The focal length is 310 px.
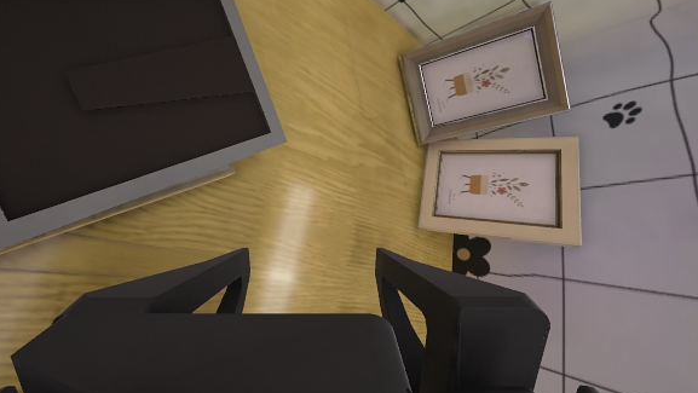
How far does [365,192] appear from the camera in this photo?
41.4 cm

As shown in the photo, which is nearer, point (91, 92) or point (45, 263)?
point (91, 92)

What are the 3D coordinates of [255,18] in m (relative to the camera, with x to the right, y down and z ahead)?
(-0.101, -0.191, 0.310)

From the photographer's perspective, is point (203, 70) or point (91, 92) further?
point (203, 70)

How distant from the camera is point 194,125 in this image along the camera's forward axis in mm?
213

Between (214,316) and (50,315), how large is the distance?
227mm

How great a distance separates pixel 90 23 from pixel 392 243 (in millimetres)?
391

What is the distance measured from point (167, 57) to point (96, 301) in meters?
0.197

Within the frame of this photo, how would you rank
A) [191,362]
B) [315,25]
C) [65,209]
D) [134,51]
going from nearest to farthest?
[191,362] → [65,209] → [134,51] → [315,25]

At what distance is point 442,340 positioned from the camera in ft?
0.255

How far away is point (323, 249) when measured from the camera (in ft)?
1.182

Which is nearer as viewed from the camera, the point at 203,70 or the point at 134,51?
the point at 134,51

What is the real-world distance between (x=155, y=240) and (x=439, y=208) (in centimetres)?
37.9

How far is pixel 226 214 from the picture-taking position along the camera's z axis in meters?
0.282

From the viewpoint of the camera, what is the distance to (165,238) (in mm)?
245

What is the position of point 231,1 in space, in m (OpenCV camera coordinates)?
(-0.097, -0.159, 0.233)

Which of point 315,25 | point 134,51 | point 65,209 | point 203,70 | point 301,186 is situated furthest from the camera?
point 315,25

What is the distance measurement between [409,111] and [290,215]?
0.896 feet

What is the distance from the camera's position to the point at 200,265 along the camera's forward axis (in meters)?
0.098

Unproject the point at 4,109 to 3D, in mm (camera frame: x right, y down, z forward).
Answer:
(-185, -47, 145)

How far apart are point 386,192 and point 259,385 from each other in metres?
0.399

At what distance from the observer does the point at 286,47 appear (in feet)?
1.099

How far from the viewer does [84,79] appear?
0.167 meters
